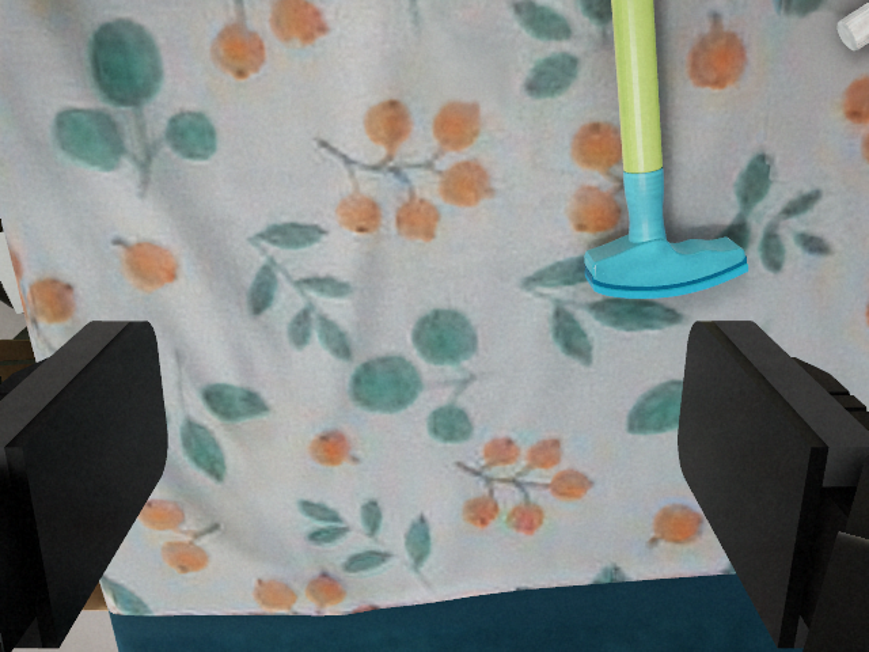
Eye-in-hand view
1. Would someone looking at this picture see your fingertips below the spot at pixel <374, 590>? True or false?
false
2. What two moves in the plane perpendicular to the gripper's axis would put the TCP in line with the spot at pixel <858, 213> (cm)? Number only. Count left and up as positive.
[-20.2, -4.3]
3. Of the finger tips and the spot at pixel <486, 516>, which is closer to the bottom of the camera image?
the spot at pixel <486, 516>
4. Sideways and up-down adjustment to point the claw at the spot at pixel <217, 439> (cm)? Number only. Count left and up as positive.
[10.9, -15.9]
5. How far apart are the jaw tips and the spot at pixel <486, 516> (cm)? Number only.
36.5
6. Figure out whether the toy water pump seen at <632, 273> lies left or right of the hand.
right
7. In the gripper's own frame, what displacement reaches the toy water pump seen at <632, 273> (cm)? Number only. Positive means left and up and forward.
[-9.0, -6.4, 26.7]
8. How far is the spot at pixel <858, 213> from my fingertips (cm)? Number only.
36.2
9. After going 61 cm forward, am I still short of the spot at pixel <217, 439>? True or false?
false
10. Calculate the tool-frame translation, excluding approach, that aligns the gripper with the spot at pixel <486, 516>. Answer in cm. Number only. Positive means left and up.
[-3.0, -20.9]
